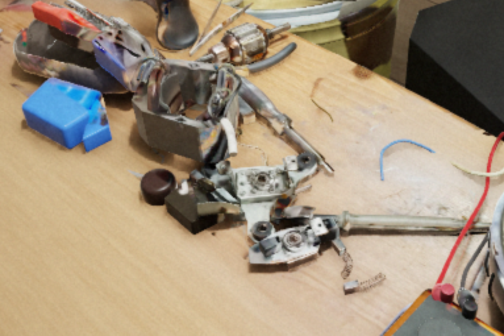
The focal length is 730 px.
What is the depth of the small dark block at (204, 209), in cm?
52.7
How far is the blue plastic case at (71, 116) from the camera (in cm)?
64.0
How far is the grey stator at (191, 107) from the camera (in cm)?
58.8
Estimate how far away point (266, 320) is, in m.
0.489
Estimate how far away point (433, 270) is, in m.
0.517
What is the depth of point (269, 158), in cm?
60.5
